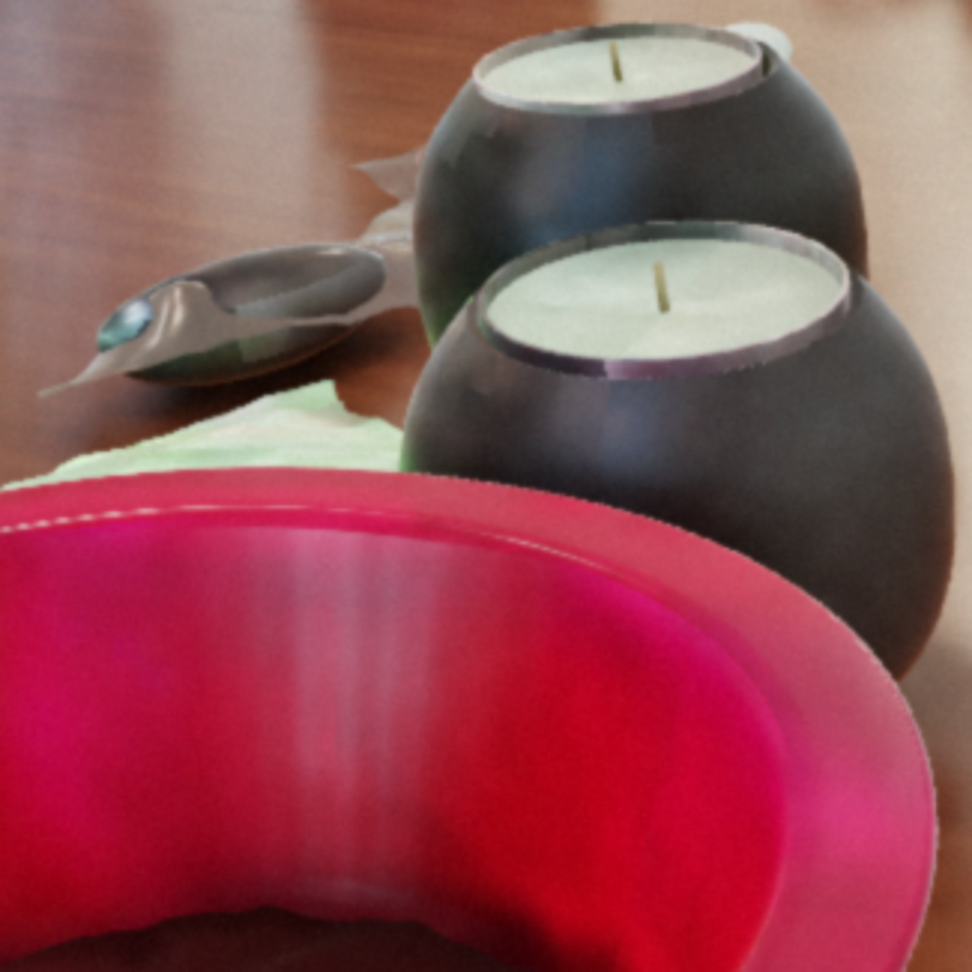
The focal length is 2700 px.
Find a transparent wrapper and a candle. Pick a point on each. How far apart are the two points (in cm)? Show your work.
Transparent wrapper: pixel (234, 339), depth ~ 42.2 cm
Candle: pixel (680, 79), depth ~ 37.3 cm
Gap across the image ~ 7.9 cm
Depth gap = 42.2 - 37.3 = 4.9 cm
Distance = sqrt(gap across the image**2 + depth gap**2) = sqrt(7.9**2 + 4.9**2) = 9.3 cm
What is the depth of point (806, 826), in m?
0.216
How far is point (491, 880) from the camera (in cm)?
27.1
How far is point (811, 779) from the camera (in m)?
0.222
